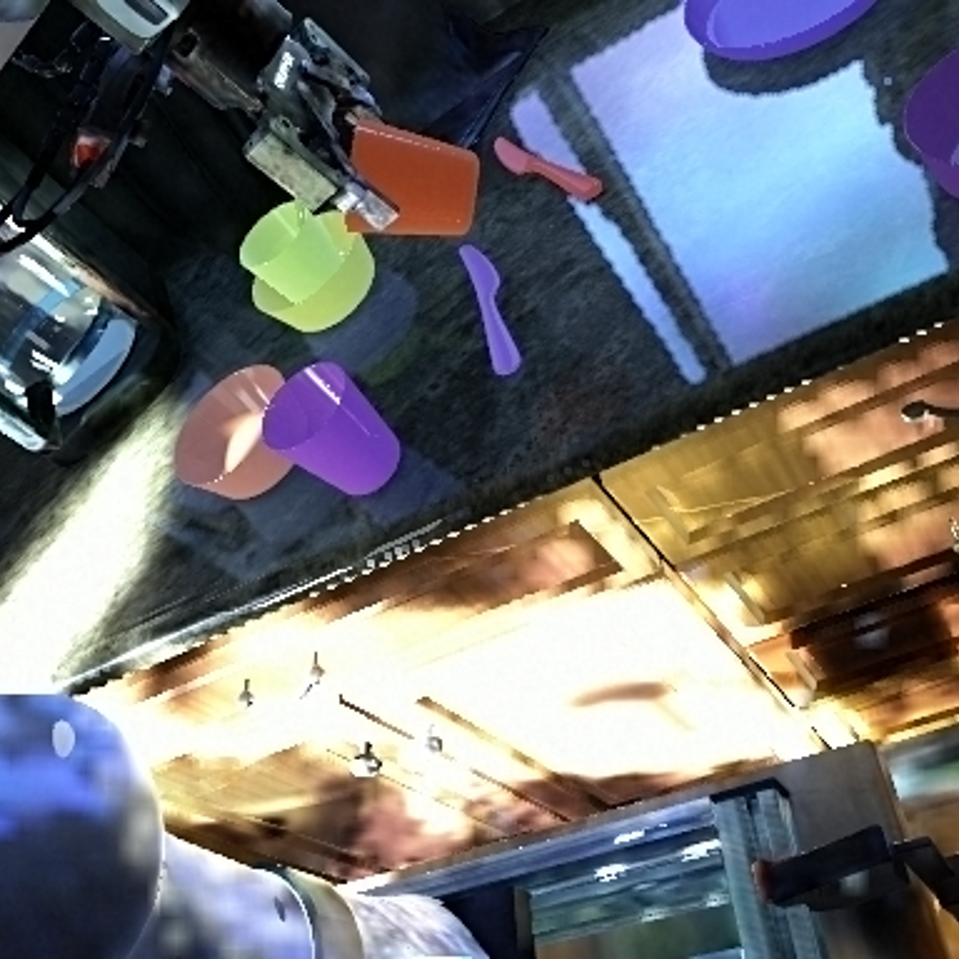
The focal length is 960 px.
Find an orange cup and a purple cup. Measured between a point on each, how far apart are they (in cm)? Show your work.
Orange cup: at (420, 176), depth ≈ 64.0 cm
Purple cup: at (348, 458), depth ≈ 69.1 cm
Offset in the image plane ≈ 19.5 cm
Depth offset = 69.1 - 64.0 = 5.1 cm
Straight-line distance = sqrt(offset in the image plane^2 + depth offset^2) = sqrt(19.5^2 + 5.1^2) = 20.2 cm
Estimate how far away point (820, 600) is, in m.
0.894
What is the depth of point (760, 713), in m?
1.073
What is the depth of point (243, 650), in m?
0.835
